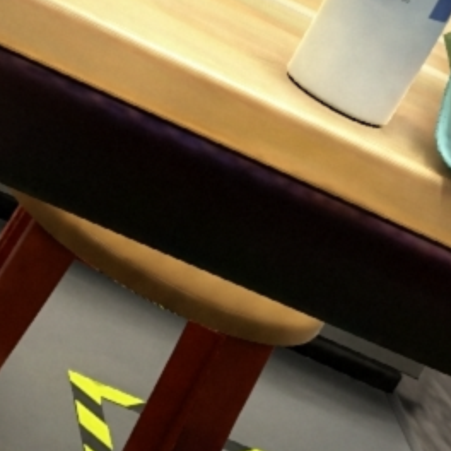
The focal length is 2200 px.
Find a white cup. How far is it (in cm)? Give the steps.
Pixel: (363, 48)
Opposite edges: (321, 5), (425, 61)
Apparent size = sqrt((425 - 321)^2 + (61 - 5)^2) = 118 px
True size: about 7.0 cm
Depth = focal length * true size / apparent size = 2200 * 7.0 / 118 = 130.5 cm
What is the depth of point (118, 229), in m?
1.289
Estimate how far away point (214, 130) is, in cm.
125.3
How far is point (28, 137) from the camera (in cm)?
125.8
